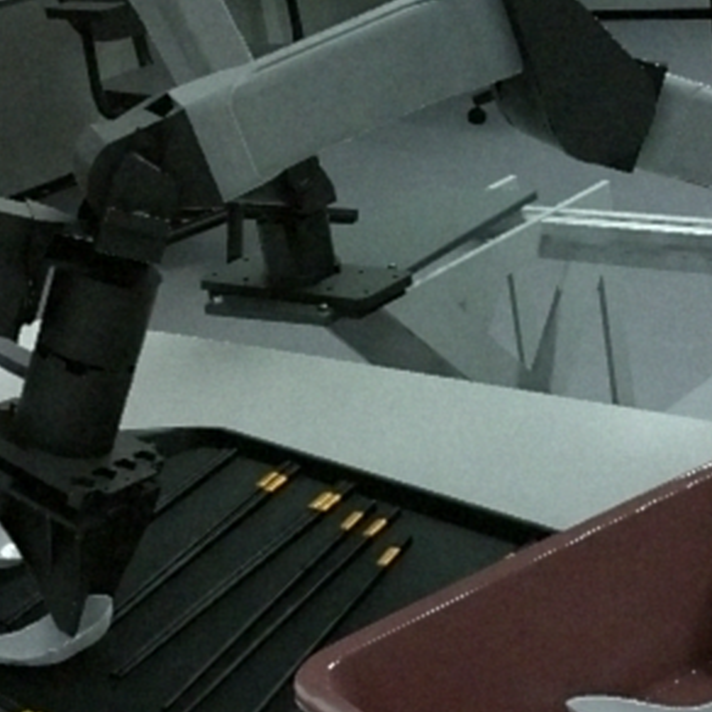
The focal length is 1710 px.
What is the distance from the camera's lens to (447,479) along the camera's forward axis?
1.119 meters

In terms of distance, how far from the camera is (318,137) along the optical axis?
91.1 centimetres

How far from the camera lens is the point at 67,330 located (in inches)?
35.77

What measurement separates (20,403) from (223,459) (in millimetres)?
265

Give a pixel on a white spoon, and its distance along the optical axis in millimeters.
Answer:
(54,644), 979 millimeters

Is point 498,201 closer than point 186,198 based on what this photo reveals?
No

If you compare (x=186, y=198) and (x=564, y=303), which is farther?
(x=564, y=303)

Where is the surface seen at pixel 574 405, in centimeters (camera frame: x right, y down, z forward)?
(15.3, 3.5, 119.6)

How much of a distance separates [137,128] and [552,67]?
0.223 metres

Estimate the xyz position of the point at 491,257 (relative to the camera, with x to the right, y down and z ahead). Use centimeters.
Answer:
(12.5, -9.1, 157.8)

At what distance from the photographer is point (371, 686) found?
2.502 feet

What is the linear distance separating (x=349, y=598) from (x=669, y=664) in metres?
0.200

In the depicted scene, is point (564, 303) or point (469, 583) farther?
point (564, 303)

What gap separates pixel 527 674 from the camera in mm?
806

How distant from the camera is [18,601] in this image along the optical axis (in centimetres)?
105.0

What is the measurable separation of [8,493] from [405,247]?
671 millimetres

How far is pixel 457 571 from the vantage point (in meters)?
0.990

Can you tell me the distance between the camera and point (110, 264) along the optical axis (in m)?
0.913
